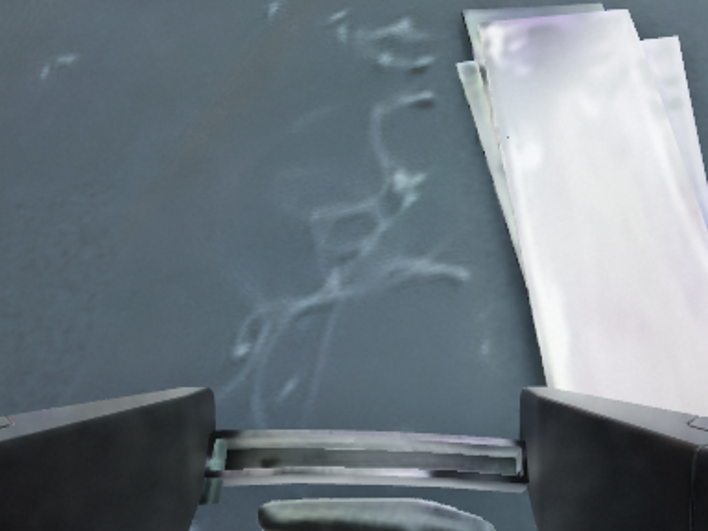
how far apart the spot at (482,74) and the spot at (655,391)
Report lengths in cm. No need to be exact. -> 11
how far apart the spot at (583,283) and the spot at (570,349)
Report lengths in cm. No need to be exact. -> 2
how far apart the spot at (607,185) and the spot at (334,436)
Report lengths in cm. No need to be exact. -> 12
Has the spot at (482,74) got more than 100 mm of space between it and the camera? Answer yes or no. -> yes
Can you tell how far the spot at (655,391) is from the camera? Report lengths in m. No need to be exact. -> 0.15
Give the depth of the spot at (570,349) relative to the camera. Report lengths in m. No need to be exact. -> 0.16
